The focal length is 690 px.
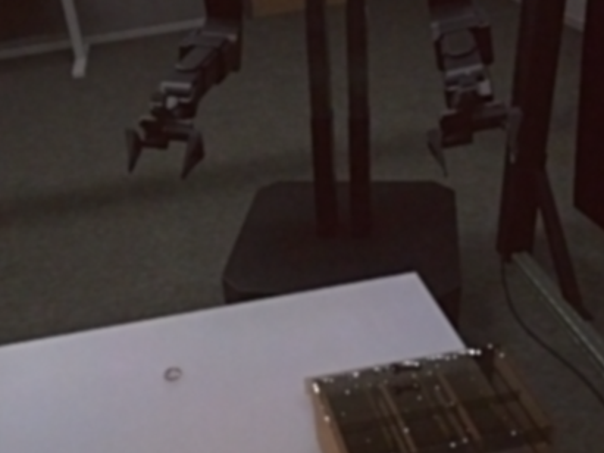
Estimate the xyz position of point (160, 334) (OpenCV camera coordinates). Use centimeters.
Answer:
(-22.5, 17.2, 107.8)

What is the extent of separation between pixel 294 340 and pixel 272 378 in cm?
8.7

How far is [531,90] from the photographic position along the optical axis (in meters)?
1.928

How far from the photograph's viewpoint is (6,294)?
7.327ft

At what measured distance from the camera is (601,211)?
82.56 inches

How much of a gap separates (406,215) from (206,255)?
0.719 m

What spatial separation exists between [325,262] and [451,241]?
1.115 ft

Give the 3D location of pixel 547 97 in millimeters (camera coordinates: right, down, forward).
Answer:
(641, -339, 1950)

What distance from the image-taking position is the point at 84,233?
2.554 meters

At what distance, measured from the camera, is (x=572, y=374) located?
1801 mm

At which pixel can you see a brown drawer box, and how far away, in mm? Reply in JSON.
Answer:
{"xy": [484, 397], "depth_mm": 796}

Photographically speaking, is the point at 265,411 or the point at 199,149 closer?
the point at 265,411

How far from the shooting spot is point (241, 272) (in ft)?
6.021

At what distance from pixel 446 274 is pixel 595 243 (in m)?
0.755

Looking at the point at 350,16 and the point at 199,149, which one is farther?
the point at 350,16

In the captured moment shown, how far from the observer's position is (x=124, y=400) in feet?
3.132

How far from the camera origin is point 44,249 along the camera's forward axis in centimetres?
247.2

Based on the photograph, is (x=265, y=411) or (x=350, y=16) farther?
(x=350, y=16)
